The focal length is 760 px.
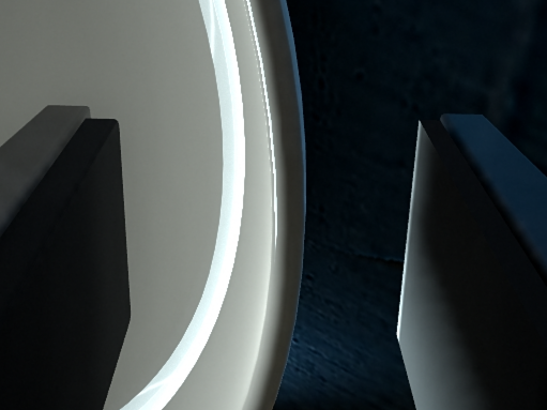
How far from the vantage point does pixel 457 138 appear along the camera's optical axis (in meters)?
0.068

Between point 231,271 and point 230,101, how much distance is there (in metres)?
0.026

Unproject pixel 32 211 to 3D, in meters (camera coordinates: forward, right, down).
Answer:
(0.053, -0.017, 0.000)

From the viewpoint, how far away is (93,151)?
0.064 meters

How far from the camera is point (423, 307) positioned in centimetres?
6.8

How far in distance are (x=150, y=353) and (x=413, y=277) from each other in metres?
0.072

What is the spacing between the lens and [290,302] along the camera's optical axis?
0.280 ft

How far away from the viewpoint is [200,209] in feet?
0.387

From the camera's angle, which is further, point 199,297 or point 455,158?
point 199,297

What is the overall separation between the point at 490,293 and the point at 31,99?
0.314 feet

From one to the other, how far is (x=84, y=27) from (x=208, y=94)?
23mm

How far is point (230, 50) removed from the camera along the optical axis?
0.341 ft

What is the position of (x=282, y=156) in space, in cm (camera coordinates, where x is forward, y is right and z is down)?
(7.8, 0.1, -0.5)

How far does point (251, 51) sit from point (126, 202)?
3.9 cm

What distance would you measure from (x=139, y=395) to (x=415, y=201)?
81 millimetres

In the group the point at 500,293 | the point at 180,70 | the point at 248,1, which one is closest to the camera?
the point at 500,293

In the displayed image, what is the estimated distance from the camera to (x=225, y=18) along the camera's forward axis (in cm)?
10.2

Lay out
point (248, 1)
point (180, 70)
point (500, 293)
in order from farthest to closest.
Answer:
point (180, 70) > point (248, 1) > point (500, 293)

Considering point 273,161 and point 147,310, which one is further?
point 147,310

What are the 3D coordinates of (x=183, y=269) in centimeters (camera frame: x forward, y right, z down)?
(12.4, -1.5, 1.0)

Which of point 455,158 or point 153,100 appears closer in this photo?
point 455,158

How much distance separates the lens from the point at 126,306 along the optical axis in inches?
3.11

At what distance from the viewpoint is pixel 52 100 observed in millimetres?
123
